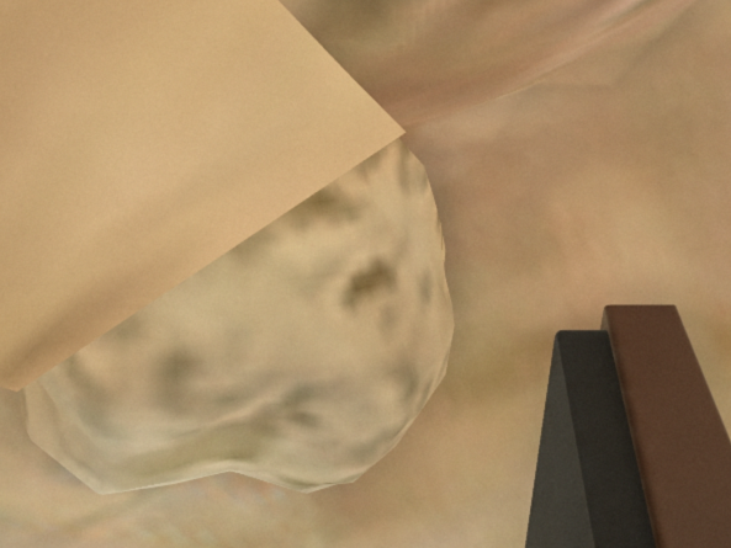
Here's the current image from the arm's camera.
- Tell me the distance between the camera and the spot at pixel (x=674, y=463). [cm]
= 7.3
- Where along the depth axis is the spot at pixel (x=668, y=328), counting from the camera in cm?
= 8.2
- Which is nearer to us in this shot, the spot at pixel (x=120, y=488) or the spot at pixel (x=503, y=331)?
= spot at pixel (x=120, y=488)
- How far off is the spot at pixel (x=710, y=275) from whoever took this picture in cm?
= 11.1
